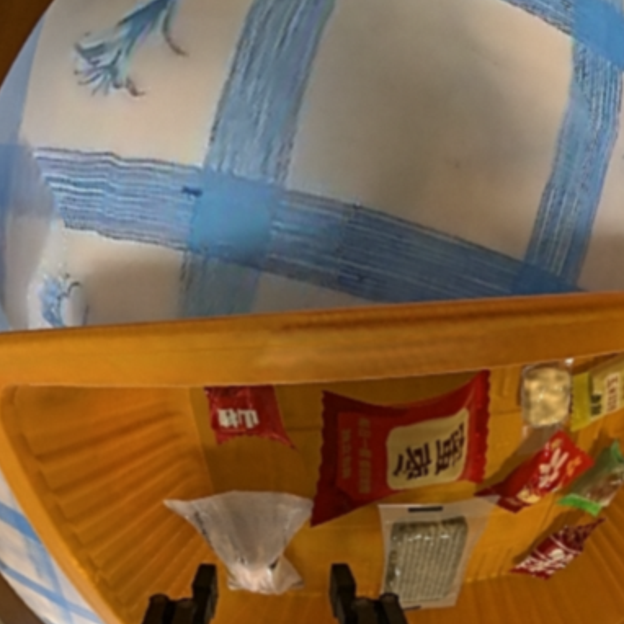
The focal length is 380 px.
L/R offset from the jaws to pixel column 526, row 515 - 0.127 meters right
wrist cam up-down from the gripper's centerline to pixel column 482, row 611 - 0.050 meters down
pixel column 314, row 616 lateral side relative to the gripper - Right
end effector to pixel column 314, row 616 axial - 0.036 meters
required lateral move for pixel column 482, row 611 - Right
